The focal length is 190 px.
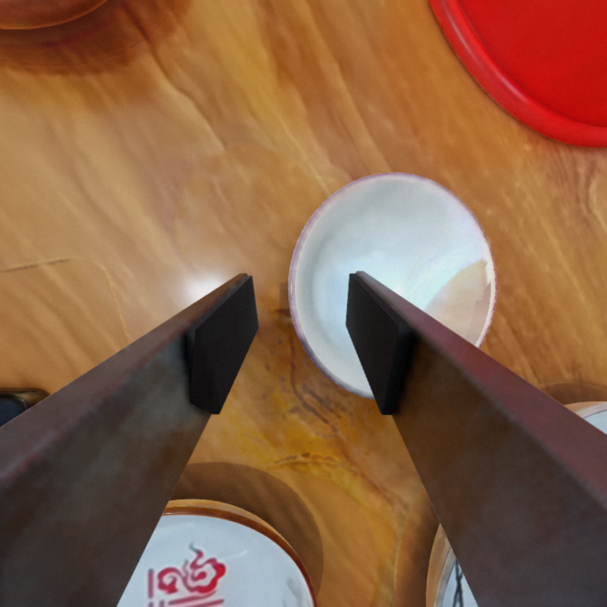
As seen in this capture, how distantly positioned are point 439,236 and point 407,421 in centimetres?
12.1

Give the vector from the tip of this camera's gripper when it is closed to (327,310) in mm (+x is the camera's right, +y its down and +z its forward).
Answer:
(19, 6, 50)

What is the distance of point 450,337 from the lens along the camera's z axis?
0.04 m

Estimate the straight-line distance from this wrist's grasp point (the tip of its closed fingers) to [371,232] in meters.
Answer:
0.08

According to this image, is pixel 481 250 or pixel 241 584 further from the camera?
pixel 241 584

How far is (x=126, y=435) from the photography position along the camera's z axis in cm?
2.9

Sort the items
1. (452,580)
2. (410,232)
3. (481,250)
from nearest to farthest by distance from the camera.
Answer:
(481,250), (410,232), (452,580)

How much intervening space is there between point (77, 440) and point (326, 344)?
0.11 metres

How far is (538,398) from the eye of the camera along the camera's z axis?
23 mm

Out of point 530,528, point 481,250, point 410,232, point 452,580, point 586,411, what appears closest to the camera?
point 530,528

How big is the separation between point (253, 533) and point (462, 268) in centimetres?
24.4

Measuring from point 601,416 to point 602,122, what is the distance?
28.7cm

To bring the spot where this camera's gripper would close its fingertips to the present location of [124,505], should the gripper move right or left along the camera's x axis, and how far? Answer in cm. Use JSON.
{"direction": "left", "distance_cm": 2.6}

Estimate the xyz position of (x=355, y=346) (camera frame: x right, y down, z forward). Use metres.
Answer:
(0.022, 0.018, 0.080)

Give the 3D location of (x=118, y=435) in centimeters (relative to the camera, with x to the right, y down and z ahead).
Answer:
(-2.7, 1.9, 2.7)

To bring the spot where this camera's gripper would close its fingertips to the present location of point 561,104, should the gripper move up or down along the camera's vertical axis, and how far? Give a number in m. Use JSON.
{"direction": "up", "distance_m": 0.177}

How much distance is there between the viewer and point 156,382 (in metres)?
0.04

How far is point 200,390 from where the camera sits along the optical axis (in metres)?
0.05

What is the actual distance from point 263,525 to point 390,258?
8.12 inches

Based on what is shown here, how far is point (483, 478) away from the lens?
2.5cm

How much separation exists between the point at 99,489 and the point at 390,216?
0.15 meters

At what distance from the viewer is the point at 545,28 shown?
14.1 centimetres

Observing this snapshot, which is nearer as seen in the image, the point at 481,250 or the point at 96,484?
the point at 96,484

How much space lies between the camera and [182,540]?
0.463ft

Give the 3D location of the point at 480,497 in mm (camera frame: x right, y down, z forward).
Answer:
(24, 27, 26)

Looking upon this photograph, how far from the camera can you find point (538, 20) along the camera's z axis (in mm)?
140
